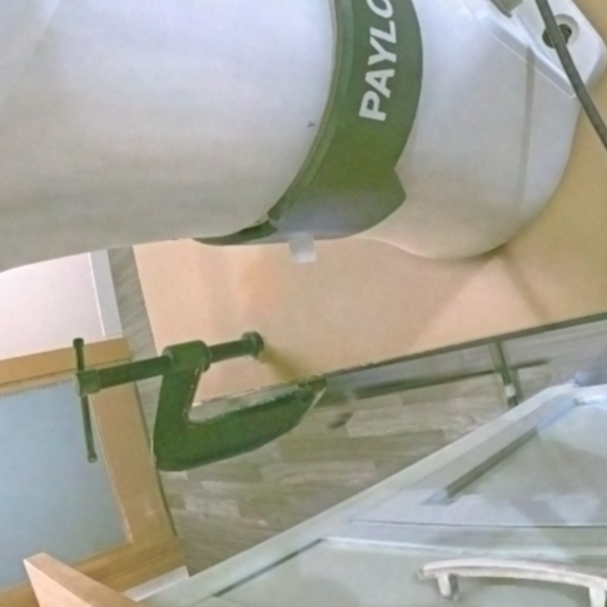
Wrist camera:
- Compared with the point at x=378, y=302, is the point at x=588, y=18 farther from the camera?
= No
- Give me the range from the camera to the point at x=149, y=275. In m, please. Roughly is fine.
= 0.50
- Could you estimate how far the point at x=324, y=95 is from the camera? In m, please. Roughly is fine.
= 0.14
- What is the depth value of the point at x=165, y=105? In m, please. Roughly is fine.
= 0.11
- What is the depth separation between the point at x=302, y=157 and the point at x=522, y=521, the farther of the two? In m, please. Roughly is fine.
= 0.23
